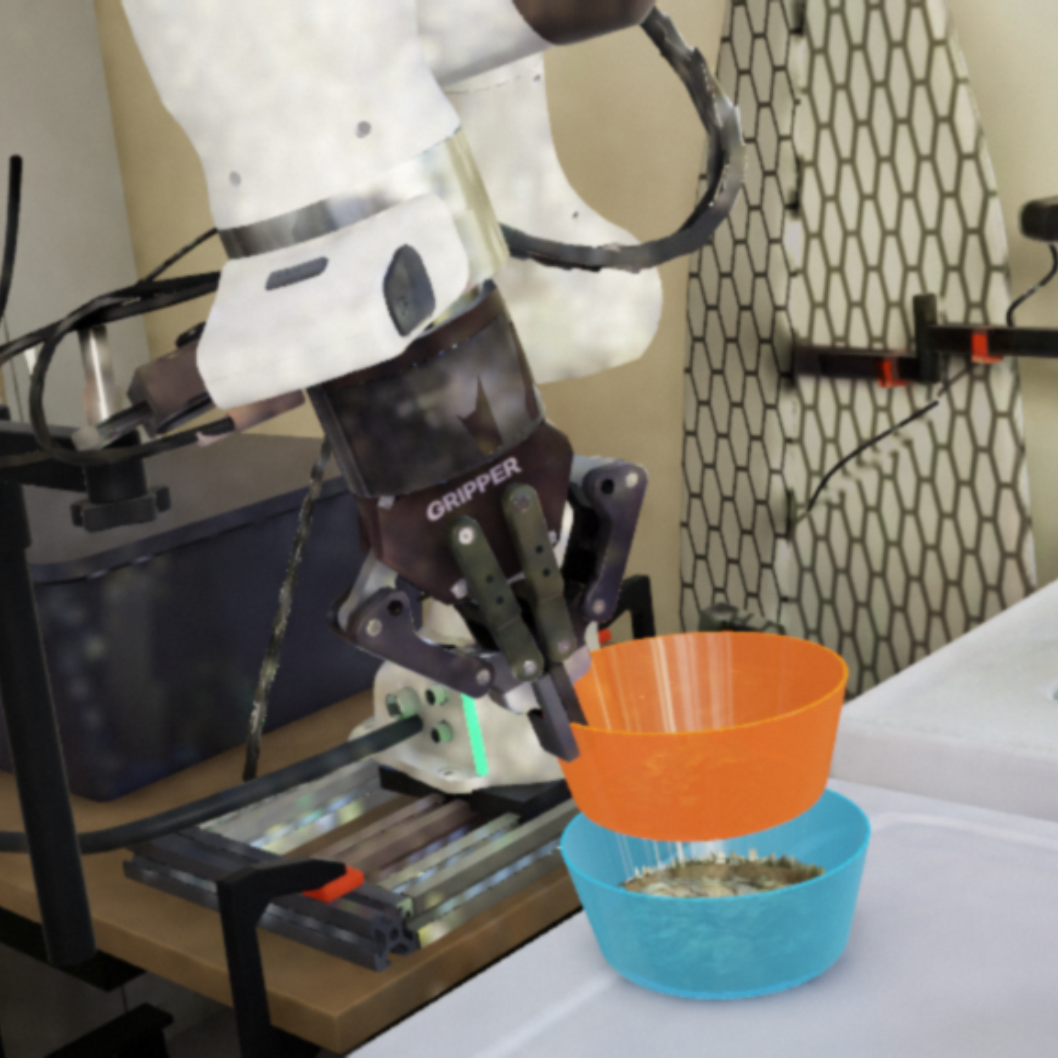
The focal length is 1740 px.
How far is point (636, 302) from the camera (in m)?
1.205
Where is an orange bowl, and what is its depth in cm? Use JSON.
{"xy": [702, 739], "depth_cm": 60.9}
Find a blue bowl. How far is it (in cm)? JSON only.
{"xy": [671, 934], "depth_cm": 63.4}
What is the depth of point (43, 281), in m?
2.307
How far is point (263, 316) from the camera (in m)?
0.522
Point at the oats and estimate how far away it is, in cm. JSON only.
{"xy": [722, 869], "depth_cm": 73.1}
